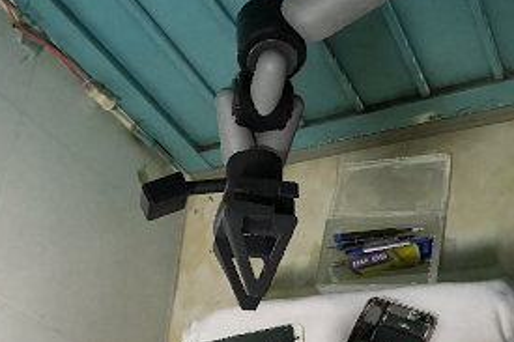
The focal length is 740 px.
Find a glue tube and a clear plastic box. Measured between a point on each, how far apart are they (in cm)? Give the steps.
Glue tube: pixel (402, 255), depth ~ 105.5 cm
Clear plastic box: pixel (391, 195), depth ~ 111.8 cm
Offset across the image ~ 9.2 cm
Depth offset = 111.8 - 105.5 = 6.3 cm
Distance = sqrt(offset across the image**2 + depth offset**2) = sqrt(9.2**2 + 6.3**2) = 11.2 cm
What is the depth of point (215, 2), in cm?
96.6
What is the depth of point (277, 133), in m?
0.718
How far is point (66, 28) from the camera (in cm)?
102.9
